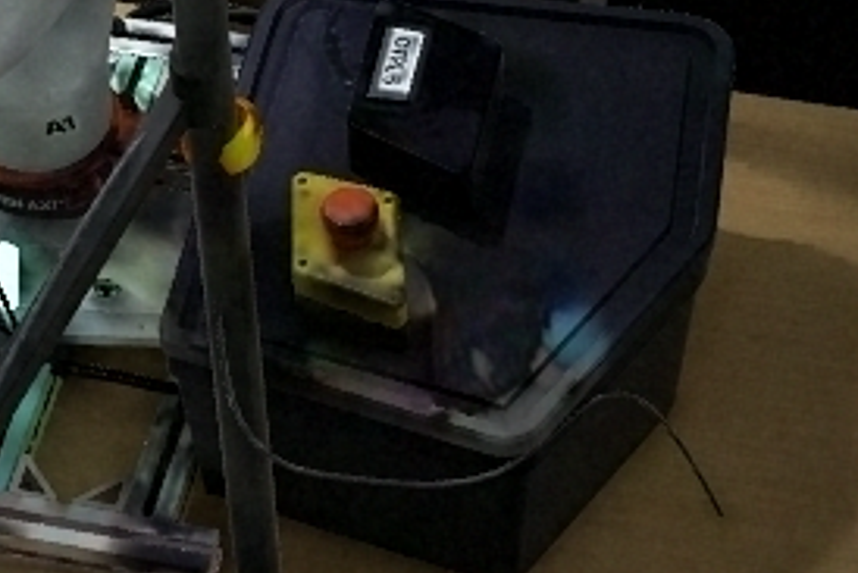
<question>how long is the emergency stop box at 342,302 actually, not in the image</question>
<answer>roughly 0.1 m</answer>
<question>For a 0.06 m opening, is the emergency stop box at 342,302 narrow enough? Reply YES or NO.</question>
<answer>NO</answer>
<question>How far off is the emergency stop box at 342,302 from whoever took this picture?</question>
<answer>roughly 2.6 m</answer>
